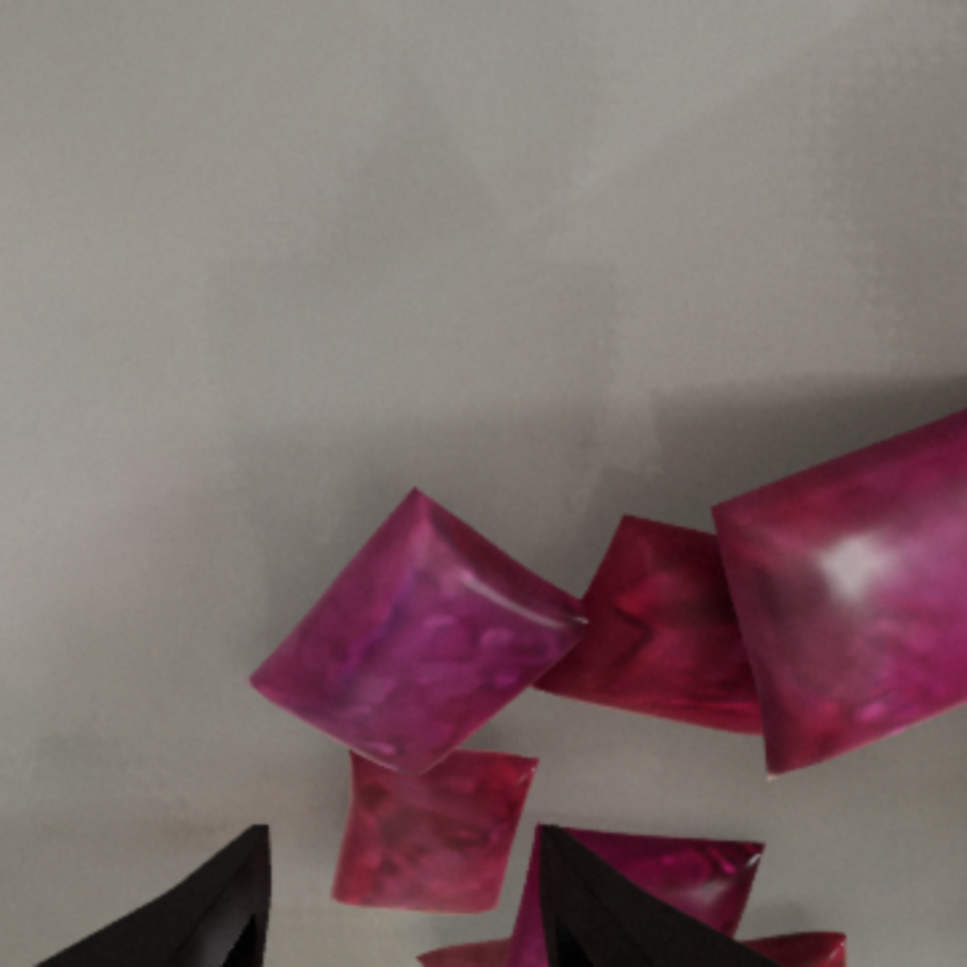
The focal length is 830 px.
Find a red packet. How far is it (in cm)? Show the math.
Location: (455, 868)
Endpoints: (346, 818), (513, 841)
Span in pixels = √((513 − 346)² + (841 − 818)²) = 169 px
Actual span ≈ 3.1 cm
Distance = focal length × actual span / span in pixels = 830 × 3.1 / 169 = 15.2 cm
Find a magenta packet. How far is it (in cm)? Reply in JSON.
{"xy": [965, 546], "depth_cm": 10.6}
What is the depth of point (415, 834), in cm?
14.7
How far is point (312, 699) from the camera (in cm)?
12.8
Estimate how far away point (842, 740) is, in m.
0.12
